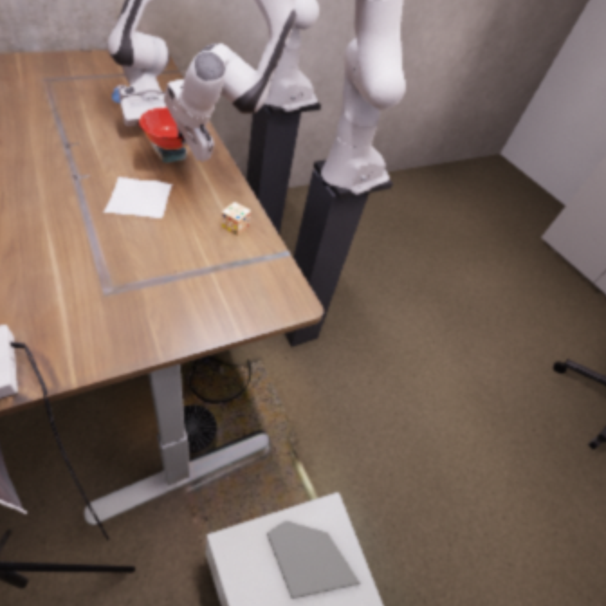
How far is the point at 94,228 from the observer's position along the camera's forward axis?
3.660 feet

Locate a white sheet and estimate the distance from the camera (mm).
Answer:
(128, 192), 1217 mm

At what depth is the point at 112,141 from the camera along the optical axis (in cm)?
135.1

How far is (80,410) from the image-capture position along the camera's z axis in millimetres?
1691

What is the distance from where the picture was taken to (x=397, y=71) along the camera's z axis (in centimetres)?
107.4

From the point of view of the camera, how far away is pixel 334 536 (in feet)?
4.355

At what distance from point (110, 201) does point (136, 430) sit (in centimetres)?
91.7

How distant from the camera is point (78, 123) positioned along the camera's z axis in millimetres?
1379

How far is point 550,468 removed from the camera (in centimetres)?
191.3

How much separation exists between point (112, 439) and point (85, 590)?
46.9 centimetres

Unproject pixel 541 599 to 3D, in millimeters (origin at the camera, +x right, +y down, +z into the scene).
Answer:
(798, 995, 1604)

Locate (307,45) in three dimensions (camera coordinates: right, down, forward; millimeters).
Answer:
(8, -1253, 2093)

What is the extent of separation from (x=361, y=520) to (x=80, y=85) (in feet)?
6.083

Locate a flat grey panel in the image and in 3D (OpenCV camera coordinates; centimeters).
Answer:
[305, 561], at (-0.2, 70.2, 126.1)

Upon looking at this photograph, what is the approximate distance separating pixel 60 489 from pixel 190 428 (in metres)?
0.469

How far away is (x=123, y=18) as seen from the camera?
46.80 inches
